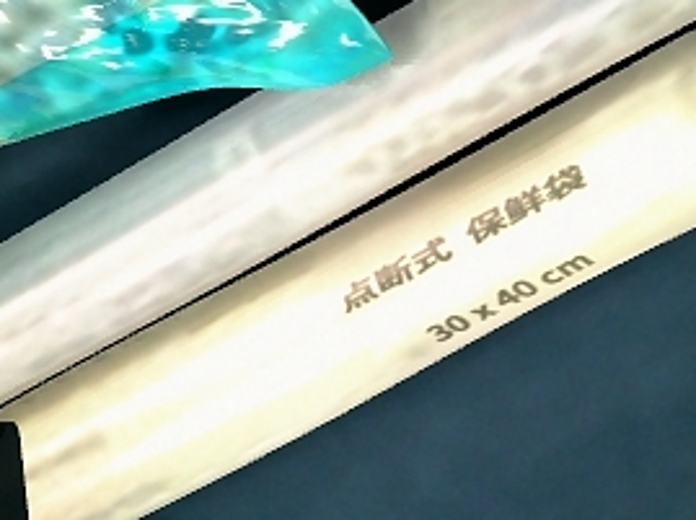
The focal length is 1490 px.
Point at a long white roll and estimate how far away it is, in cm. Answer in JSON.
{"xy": [596, 164], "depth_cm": 36.0}
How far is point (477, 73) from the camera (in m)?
0.349
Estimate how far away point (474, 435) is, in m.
0.425
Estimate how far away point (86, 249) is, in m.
0.369
